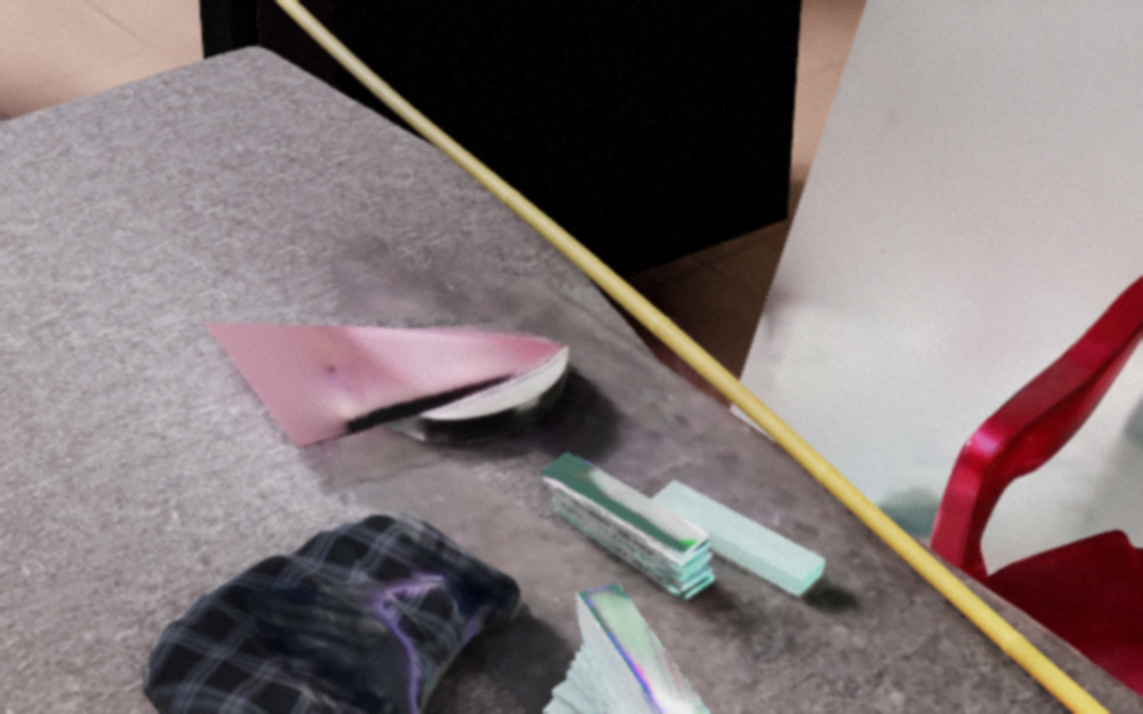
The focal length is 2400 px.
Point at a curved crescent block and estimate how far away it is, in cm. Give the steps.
Location: (499, 409)
Edges: (479, 393), (498, 435)
Apparent size = sqrt((498 - 479)**2 + (435 - 393)**2) = 46 px
Real size ~ 3.3 cm
Depth = focal length * real size / apparent size = 2400 * 3.3 / 46 = 172.2 cm
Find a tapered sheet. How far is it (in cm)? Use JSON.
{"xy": [324, 400], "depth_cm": 165.0}
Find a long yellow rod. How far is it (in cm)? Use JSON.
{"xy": [615, 290], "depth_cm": 183.0}
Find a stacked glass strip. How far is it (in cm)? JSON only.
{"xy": [574, 473], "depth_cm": 158.7}
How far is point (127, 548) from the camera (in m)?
1.537
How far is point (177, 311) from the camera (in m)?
1.756
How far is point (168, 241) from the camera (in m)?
1.829
